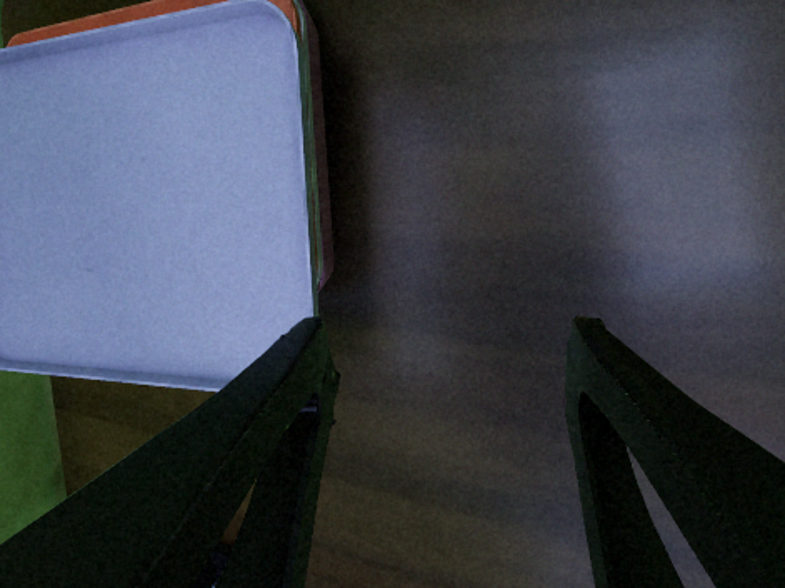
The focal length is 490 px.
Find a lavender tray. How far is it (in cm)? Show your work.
Pixel: (114, 150)
Edges: (108, 26), (162, 386)
Size in pixels = sqrt((162 - 108)^2 + (386 - 26)^2) = 364 px
True size ≈ 22.6 cm
Depth = focal length * true size / size in pixels = 490 * 22.6 / 364 = 30.4 cm
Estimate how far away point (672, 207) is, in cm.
30.7
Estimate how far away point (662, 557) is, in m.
0.076
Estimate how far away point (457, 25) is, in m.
0.331
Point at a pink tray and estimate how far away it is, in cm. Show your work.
Pixel: (317, 122)
Edges: (309, 13), (326, 282)
Size in pixels = sqrt((326 - 309)^2 + (282 - 13)^2) = 270 px
True size ≈ 18.5 cm
Depth = focal length * true size / size in pixels = 490 * 18.5 / 270 = 33.6 cm
